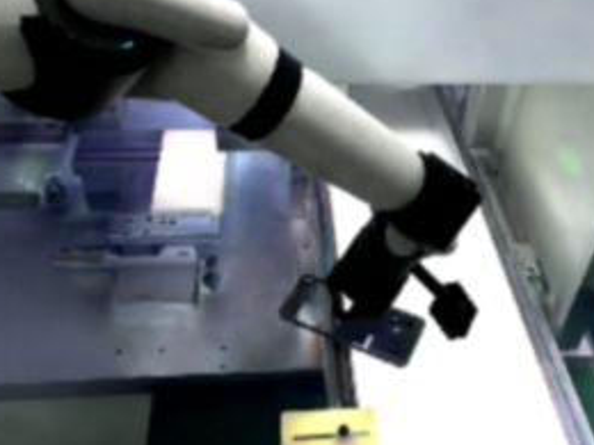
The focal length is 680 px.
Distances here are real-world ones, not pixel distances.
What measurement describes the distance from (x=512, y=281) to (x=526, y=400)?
180mm

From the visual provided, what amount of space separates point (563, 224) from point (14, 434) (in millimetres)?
784

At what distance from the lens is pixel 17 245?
40.28 inches

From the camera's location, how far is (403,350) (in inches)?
31.01

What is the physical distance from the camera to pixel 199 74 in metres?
0.402

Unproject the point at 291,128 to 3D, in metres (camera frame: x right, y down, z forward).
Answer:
(-0.003, -0.060, 0.434)

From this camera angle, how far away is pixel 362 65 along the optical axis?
22.83 inches

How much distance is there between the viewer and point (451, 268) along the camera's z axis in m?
0.894

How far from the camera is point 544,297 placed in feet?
2.859

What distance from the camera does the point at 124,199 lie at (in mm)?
965

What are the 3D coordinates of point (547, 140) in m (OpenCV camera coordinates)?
(0.334, -0.110, 0.881)

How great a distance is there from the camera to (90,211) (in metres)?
1.078

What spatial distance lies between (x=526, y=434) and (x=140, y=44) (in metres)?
0.580

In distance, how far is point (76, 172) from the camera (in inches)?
39.99

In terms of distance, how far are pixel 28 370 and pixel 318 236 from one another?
40.4 centimetres

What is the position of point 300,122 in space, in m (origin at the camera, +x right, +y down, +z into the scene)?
(0.003, -0.065, 0.433)

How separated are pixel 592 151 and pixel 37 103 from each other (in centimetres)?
61.6
